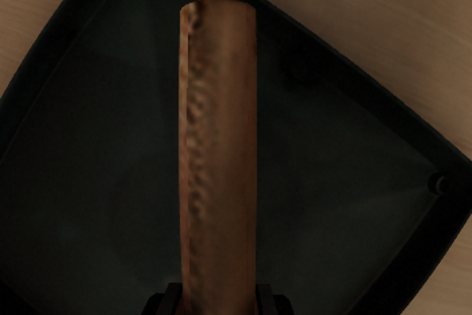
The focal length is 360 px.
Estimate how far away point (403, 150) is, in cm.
21.3
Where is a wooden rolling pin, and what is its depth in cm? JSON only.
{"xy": [222, 129], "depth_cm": 11.5}
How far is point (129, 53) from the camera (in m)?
0.21
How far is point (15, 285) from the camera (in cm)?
21.1
